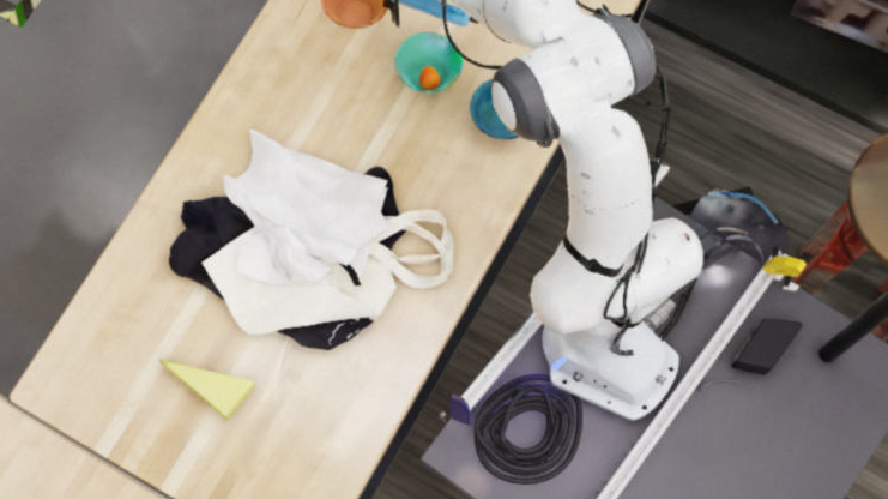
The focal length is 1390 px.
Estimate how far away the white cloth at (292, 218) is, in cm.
235.6
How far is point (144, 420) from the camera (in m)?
2.334
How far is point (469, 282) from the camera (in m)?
2.389
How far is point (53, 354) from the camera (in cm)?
237.9
